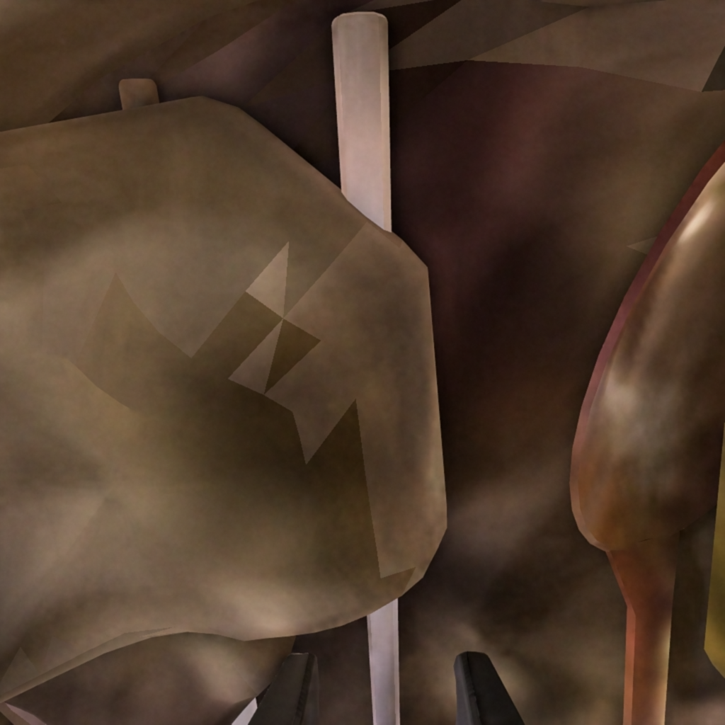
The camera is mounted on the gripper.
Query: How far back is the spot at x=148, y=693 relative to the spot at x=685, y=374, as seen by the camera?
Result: 2.1 cm
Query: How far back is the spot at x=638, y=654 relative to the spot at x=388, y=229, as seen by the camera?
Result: 2.1 cm
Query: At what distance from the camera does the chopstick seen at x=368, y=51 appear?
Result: 5.9 cm
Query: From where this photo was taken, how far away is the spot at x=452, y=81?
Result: 6.5 cm
